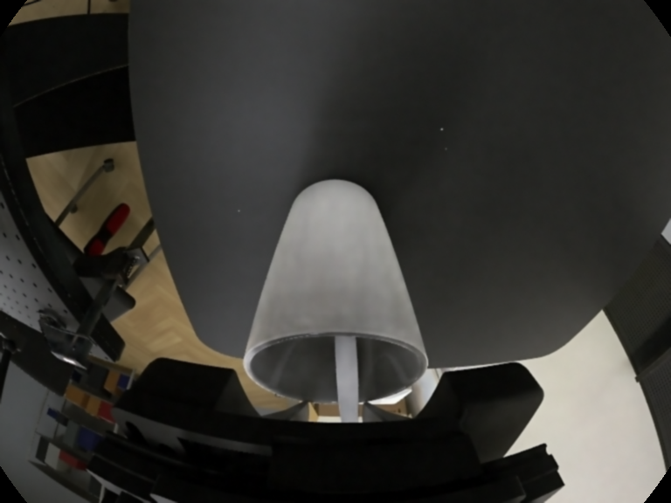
What is the true 3D distance from the white spoon located at <348, 375> to pixel <223, 247>?
About 156 mm.

Estimate the true distance between pixel <281, 67> and pixel <275, 51>.
About 11 mm.

Compared with the white spoon located at <348, 375>, is pixel <219, 380> closer to the camera? Yes or no?
Yes.

How far is pixel <570, 370> from where the picture was taken?
About 649 mm.

